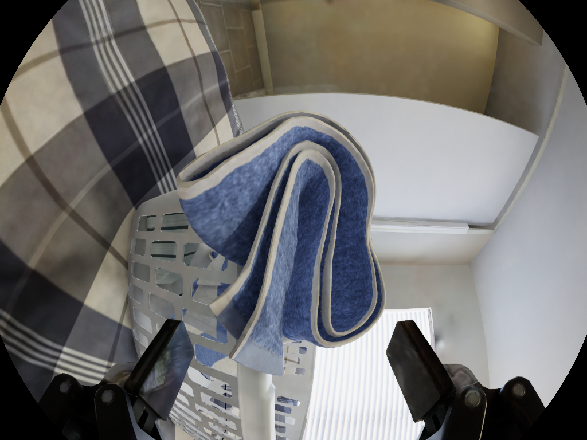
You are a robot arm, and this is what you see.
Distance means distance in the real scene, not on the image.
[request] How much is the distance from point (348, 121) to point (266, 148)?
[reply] 107.3 centimetres.
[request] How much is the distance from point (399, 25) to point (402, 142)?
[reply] 105.6 centimetres.
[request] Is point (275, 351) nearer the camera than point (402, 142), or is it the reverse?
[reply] Point (275, 351).
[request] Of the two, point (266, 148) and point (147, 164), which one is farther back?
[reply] Point (147, 164).
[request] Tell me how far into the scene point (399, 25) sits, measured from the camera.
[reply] 102.1 centimetres.
